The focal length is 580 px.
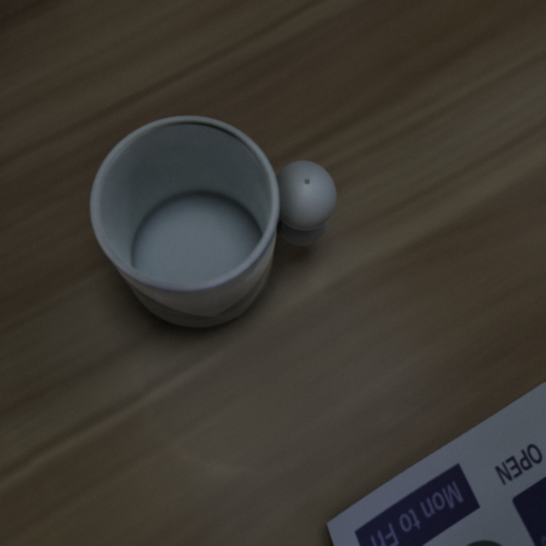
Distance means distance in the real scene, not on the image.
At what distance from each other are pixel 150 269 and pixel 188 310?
0.066 meters

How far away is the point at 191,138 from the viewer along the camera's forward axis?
300 mm

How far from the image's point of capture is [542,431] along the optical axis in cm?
34.2

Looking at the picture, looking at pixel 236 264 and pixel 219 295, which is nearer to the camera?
pixel 219 295

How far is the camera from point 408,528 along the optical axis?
0.322 metres

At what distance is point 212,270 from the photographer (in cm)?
35.6

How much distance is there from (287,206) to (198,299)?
2.52 inches

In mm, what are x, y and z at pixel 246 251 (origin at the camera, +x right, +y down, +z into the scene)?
(-16, -14, 360)

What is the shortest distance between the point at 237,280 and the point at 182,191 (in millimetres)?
110

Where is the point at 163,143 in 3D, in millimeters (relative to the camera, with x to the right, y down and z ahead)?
(-57, -67, 300)

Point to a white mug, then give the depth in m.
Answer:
[177, 197], 0.366 m

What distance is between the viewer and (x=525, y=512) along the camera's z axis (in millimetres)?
329

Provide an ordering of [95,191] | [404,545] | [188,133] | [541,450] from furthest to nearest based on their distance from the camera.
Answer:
1. [541,450]
2. [404,545]
3. [188,133]
4. [95,191]

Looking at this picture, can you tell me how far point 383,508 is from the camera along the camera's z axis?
0.325 metres

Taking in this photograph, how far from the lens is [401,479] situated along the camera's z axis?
1.084 ft

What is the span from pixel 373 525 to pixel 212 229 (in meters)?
0.196

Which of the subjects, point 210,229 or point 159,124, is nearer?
point 159,124

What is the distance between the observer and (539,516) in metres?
0.329
